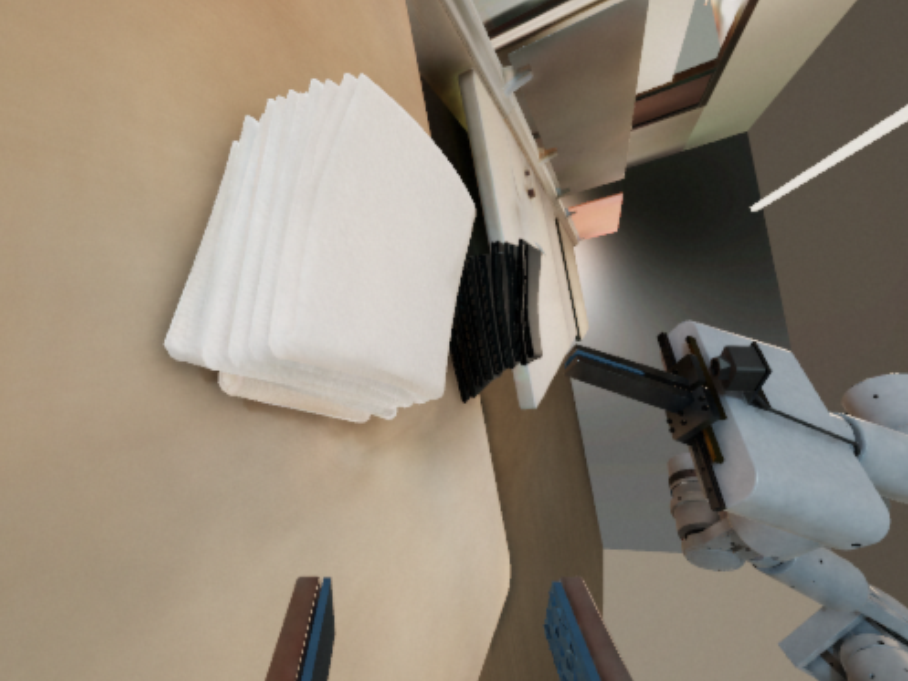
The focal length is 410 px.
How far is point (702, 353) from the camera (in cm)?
32.7
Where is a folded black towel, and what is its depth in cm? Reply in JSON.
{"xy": [492, 369], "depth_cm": 50.3}
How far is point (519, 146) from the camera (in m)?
1.43
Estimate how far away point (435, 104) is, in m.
0.94
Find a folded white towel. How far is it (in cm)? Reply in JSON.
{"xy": [375, 289], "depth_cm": 21.5}
